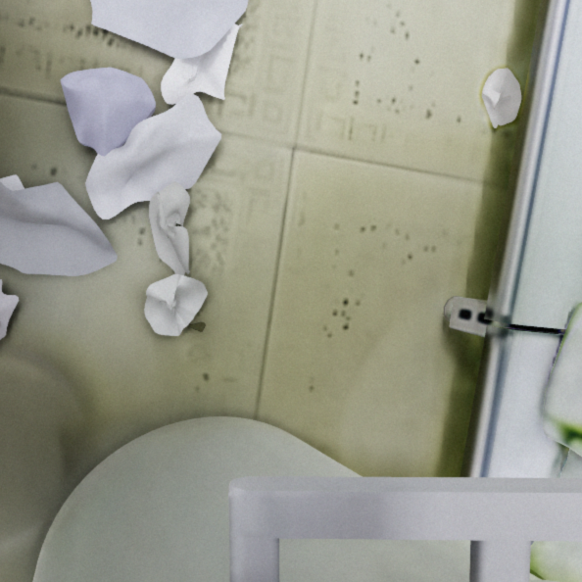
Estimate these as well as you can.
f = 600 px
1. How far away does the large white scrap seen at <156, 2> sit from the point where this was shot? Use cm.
45.4 centimetres
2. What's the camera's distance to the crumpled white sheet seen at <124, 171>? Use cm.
45.1 centimetres
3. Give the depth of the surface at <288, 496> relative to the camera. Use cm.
9.3 centimetres
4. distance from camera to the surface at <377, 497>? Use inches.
3.7 inches
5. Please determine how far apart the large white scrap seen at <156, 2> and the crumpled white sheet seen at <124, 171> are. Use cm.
13.4 centimetres
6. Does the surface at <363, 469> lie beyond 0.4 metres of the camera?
Yes
